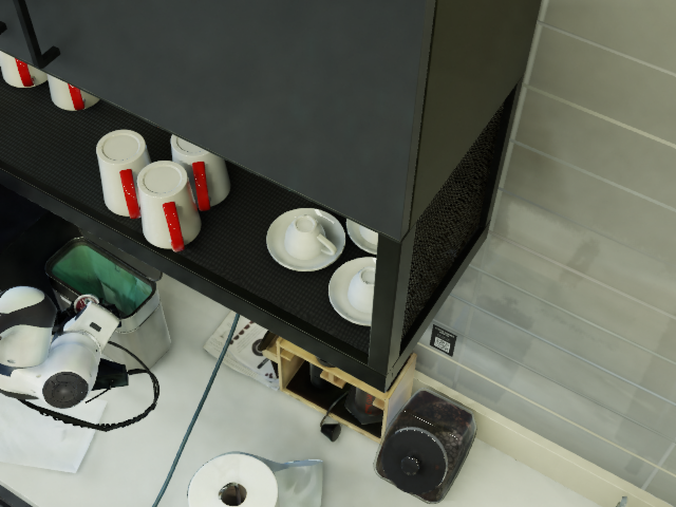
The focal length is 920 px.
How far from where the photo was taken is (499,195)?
140.2 centimetres

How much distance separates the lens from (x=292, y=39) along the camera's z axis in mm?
897

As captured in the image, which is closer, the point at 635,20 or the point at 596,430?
the point at 635,20

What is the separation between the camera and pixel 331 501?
1.84 m

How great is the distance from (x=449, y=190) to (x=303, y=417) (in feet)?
3.00

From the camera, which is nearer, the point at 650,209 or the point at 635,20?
the point at 635,20

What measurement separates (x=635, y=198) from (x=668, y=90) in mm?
191

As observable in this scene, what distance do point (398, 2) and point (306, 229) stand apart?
60.3 centimetres

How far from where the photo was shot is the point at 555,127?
1246 mm

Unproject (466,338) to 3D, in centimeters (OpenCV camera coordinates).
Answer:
(24.0, 15.9, 172.4)

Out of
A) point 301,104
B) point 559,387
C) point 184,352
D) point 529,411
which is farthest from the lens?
point 184,352

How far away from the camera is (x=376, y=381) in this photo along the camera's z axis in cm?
129.5

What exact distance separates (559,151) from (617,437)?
66.1 cm

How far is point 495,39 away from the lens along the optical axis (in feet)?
3.32

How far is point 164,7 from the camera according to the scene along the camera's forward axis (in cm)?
97.0

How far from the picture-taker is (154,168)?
4.429 feet

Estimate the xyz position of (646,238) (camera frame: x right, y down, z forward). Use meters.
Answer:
(0.435, -0.022, 1.297)
